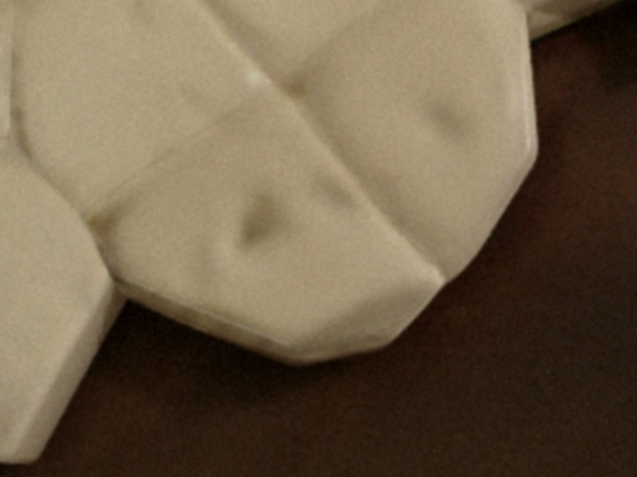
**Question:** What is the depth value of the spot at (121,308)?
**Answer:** 223mm

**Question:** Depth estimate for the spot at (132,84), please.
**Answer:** 214mm

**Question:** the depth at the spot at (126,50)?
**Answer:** 215mm

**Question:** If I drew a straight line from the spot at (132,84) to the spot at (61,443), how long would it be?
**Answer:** 75mm

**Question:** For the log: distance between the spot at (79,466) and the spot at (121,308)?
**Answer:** 33mm

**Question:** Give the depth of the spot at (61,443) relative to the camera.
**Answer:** 219mm

